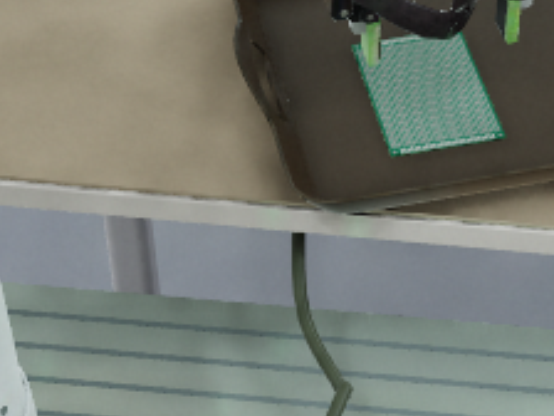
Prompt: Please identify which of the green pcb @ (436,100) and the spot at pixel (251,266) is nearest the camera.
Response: the green pcb @ (436,100)

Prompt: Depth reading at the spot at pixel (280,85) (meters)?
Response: roughly 1.37 m

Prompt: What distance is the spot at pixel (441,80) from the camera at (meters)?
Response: roughly 1.37 m

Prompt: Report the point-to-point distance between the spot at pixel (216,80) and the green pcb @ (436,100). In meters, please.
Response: roughly 0.16 m

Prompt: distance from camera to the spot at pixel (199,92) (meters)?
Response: roughly 1.38 m

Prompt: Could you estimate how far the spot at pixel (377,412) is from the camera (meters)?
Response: roughly 1.34 m

